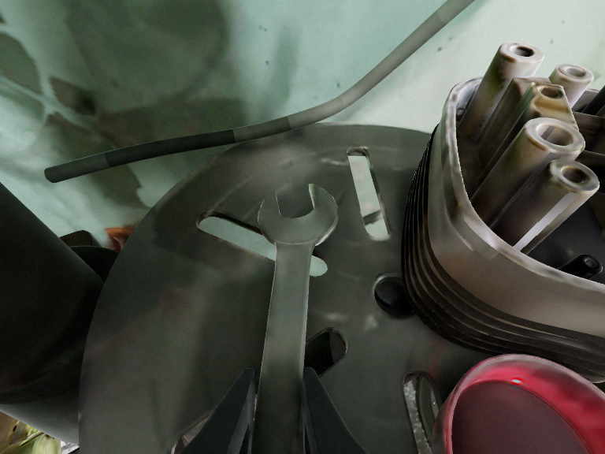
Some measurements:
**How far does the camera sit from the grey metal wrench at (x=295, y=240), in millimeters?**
130 mm

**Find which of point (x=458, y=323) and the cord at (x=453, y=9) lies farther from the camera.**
the cord at (x=453, y=9)

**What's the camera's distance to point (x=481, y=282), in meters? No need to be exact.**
0.11 m

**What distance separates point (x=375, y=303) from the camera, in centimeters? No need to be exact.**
15 cm

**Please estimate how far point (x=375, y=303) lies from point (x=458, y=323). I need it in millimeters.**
37 mm

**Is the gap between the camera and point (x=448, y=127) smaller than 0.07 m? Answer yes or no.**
no

